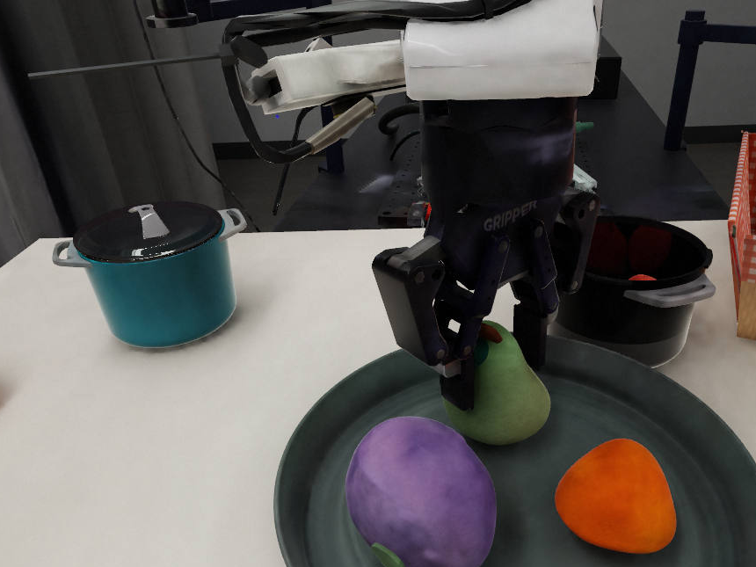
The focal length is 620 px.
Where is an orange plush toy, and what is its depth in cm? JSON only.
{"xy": [613, 514], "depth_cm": 28.7}
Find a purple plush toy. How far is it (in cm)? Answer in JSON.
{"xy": [404, 514], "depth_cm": 26.6}
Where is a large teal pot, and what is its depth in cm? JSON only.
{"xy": [140, 301], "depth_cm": 47.0}
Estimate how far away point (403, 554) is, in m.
0.270
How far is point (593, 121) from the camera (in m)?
1.233
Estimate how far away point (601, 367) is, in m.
0.411
